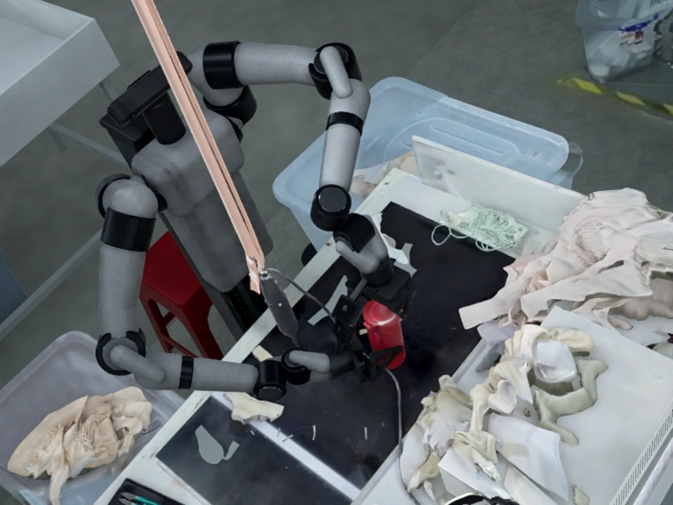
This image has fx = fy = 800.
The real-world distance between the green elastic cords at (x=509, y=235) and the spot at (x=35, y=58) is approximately 6 ft.
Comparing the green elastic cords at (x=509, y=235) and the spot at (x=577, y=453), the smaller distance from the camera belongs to the spot at (x=577, y=453).
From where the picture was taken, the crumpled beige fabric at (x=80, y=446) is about 6 ft away.
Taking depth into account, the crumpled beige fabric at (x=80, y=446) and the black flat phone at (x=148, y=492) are 1 ft apart.
